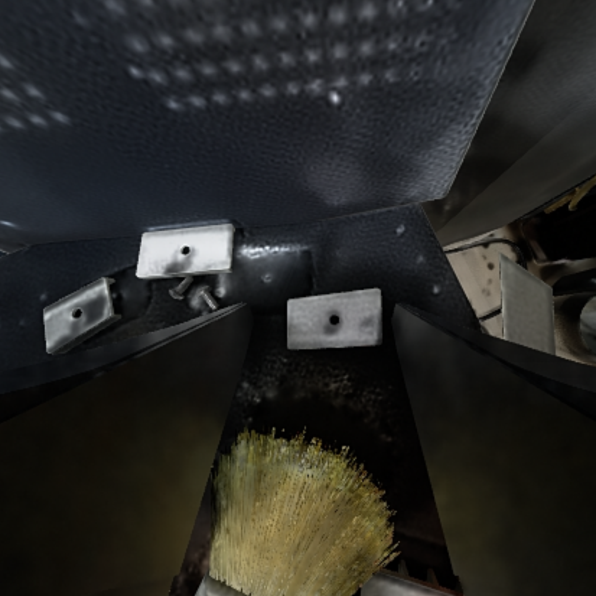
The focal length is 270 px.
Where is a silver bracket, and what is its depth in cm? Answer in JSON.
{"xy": [163, 244], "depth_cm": 11.0}
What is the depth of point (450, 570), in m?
0.095
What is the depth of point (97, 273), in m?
0.115
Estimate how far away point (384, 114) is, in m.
0.076
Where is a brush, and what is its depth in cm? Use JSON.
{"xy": [303, 547], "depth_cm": 7.9}
